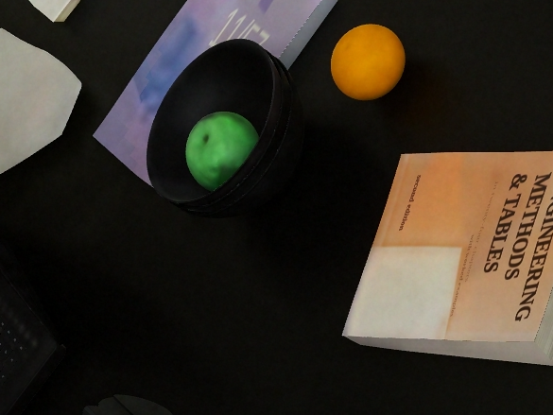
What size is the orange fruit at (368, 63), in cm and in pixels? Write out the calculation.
True size ~ 7.3 cm
Edges: (368, 24), (368, 100)
Size in the image = 100 - 24 = 76 px
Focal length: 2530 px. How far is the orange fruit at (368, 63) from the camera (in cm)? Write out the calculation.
Distance = focal length * true size / size in the image = 2530 * 7.3 / 76 = 243.0 cm
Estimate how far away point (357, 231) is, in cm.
239.5
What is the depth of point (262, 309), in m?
2.435
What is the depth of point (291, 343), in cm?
237.9
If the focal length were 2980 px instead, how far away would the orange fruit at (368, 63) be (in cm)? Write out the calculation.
Distance = focal length * true size / size in the image = 2980 * 7.3 / 76 = 286.2 cm
